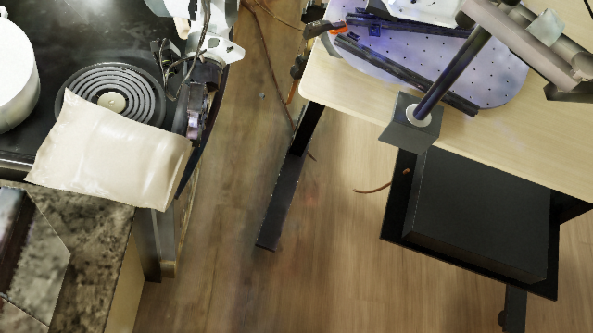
Can you tell if the spot at pixel (579, 269) is more than 5000 mm away from the camera?
No
How far back from the lens is the bag at (91, 163)? Answer in mm. Tell me briefly.
I'd say 928 mm.
What depth would a depth sensor at the camera report for the spot at pixel (198, 236)? Answer in mm. Tell me briefly.
The spot at pixel (198, 236) sits about 1933 mm away.
Depth check: which is nearer the camera, the spot at pixel (469, 88) or the spot at pixel (283, 0)? Tell me briefly.
The spot at pixel (469, 88) is in front.
What's the z-distance of the spot at pixel (46, 305) from the camera? Answer in mm. Tell me briefly.
It's about 888 mm away.
The spot at pixel (27, 86) — depth? Answer in mm. Tell me briefly.
That's 954 mm.
What's the depth to the spot at pixel (221, 61)? Answer in mm. Tell me briefly.
The spot at pixel (221, 61) sits about 1052 mm away.
Not the pixel distance, the real one: how far is the bag at (91, 163) from the spot at pixel (198, 236)? Answer in mm. Tell me briefly.
Close to 1041 mm.
